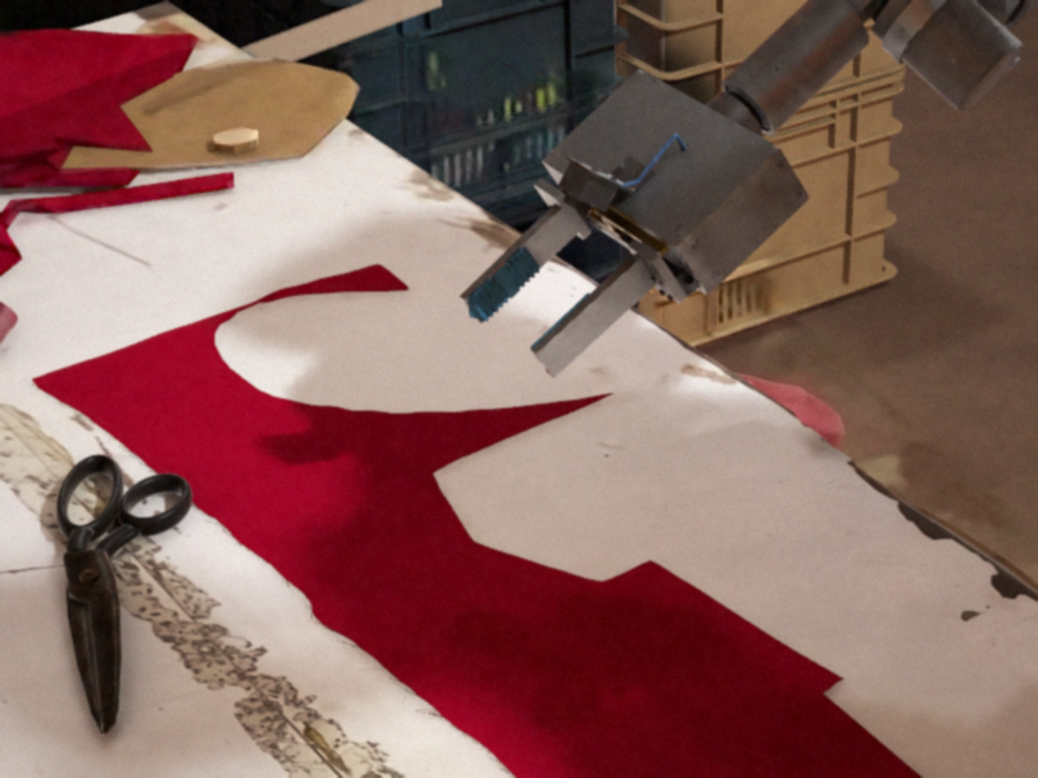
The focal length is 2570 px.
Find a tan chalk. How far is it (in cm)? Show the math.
Pixel: (242, 135)
Opposite edges: (213, 139), (258, 139)
Size in pixels = 258 − 213 = 45 px
Actual size ≈ 3.4 cm
Distance from the camera = focal length × actual size ÷ size in pixels = 2570 × 3.4 ÷ 45 = 194.2 cm
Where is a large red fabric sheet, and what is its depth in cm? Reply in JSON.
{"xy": [371, 501], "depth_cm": 154.9}
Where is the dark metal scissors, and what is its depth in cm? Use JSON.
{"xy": [95, 650], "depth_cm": 140.5}
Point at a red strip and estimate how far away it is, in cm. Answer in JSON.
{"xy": [173, 191], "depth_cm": 192.7}
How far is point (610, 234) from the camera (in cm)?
151.8
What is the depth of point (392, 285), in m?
1.796
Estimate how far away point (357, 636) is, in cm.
142.6
